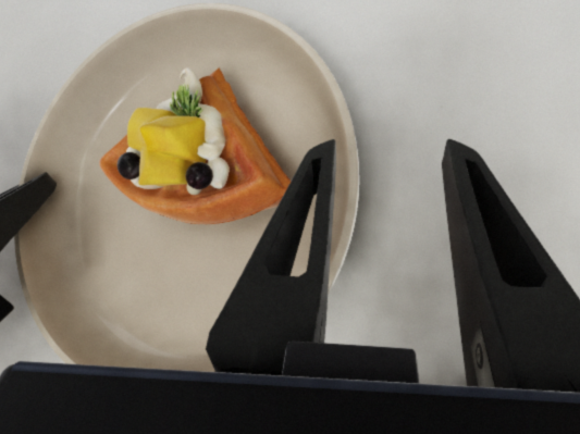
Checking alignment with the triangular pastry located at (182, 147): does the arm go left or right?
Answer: left
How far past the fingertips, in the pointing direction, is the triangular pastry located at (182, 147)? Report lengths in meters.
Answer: about 0.050 meters
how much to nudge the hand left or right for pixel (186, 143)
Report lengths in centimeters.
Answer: left: 8.5 centimeters
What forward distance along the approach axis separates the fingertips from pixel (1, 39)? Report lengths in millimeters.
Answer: about 219 millimeters
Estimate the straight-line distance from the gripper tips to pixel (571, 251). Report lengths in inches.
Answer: about 4.6 inches
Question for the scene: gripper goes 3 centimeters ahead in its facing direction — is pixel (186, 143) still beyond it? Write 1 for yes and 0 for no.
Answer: 1
